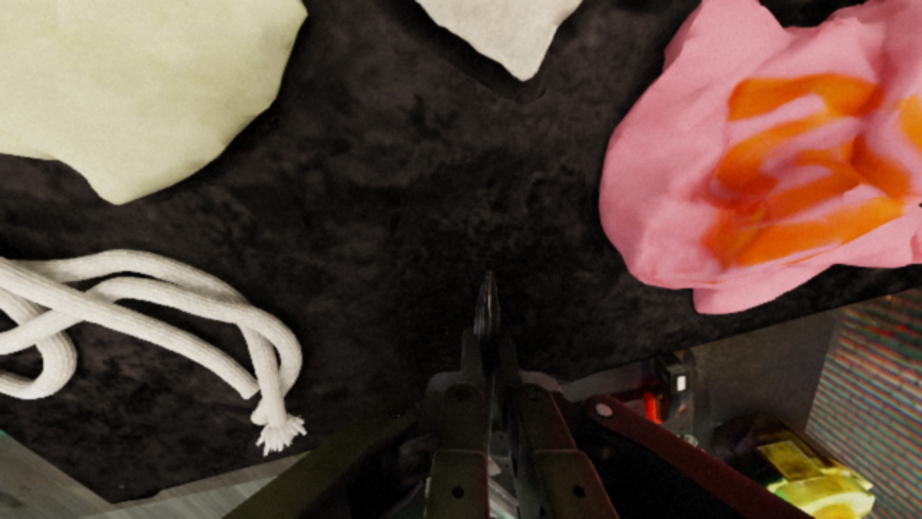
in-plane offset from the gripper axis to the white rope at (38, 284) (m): left 0.243, up 0.020
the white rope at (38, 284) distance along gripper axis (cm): 3.0
